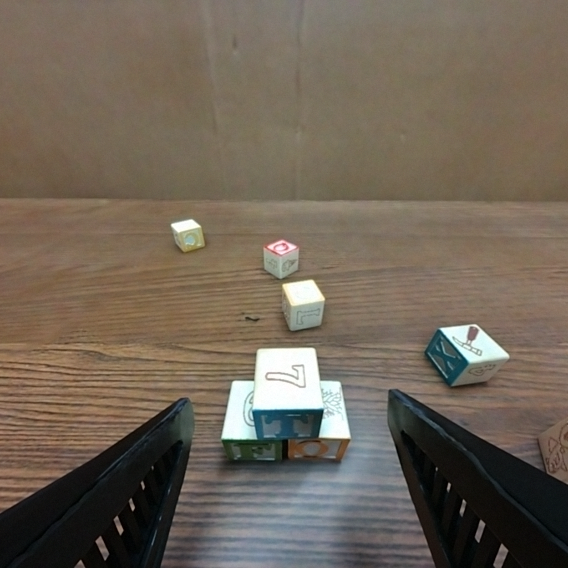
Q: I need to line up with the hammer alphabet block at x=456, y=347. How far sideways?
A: 11.3 cm to the right
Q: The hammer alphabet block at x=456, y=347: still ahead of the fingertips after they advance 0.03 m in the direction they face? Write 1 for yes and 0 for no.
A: 1
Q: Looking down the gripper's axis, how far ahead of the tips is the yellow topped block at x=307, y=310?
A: 10.5 cm
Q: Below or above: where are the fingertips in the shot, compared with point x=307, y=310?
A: below
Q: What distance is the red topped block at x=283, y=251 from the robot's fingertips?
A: 18.4 cm
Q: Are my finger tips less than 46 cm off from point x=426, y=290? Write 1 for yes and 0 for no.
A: 1
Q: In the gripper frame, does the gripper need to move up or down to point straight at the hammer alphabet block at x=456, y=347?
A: down
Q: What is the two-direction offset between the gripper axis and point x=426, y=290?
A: 15.2 cm to the right, then 1.1 cm down
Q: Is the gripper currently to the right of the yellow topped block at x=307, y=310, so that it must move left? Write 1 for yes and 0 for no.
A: 0
